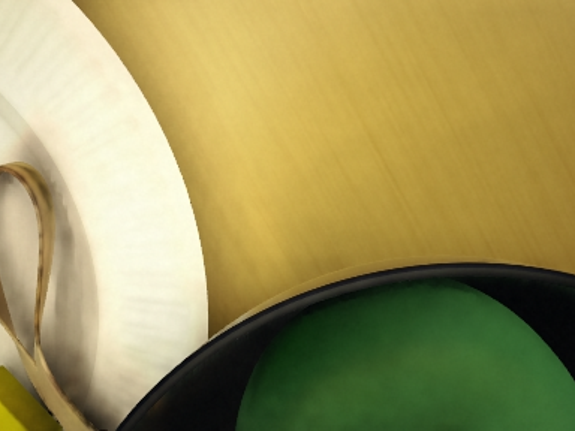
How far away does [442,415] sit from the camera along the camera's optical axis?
0.349 ft

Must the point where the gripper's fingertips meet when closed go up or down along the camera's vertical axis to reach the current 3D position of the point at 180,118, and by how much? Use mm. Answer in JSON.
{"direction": "up", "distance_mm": 51}

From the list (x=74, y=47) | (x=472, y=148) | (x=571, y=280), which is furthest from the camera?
(x=472, y=148)

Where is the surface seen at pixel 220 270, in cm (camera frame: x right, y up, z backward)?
(-2.0, -1.6, -19.1)

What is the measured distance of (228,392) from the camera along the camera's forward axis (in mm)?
180

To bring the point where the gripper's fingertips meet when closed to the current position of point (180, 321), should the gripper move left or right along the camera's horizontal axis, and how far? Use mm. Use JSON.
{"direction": "left", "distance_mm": 25}

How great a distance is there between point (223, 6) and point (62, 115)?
52 mm

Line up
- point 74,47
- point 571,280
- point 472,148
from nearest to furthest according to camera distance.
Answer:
point 571,280 → point 74,47 → point 472,148

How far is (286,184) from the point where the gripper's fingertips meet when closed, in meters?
0.095

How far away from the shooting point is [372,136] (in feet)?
0.596

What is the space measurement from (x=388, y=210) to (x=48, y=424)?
0.383 feet

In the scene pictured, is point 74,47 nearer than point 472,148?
Yes

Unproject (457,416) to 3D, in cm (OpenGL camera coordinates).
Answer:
(2.8, -3.4, -10.6)

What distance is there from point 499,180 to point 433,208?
0.020 m

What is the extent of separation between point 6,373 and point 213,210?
0.258 ft

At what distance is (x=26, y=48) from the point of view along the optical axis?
6.47 inches

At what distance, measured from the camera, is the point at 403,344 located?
0.384ft

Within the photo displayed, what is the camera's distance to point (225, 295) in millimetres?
193

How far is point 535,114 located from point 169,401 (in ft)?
0.406

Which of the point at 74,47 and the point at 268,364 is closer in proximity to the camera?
the point at 268,364

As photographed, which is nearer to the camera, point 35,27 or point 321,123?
point 35,27

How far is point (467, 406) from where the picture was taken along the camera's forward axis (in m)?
0.107

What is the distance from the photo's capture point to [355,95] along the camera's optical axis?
18.0 cm

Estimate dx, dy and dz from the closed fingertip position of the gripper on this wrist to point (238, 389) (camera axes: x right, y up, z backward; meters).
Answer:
(-0.011, -0.026, -0.086)

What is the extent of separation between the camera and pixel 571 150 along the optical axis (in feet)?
0.589

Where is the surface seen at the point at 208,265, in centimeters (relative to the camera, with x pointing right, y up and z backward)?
(-2.3, -1.5, -19.1)

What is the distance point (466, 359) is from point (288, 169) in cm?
8.7
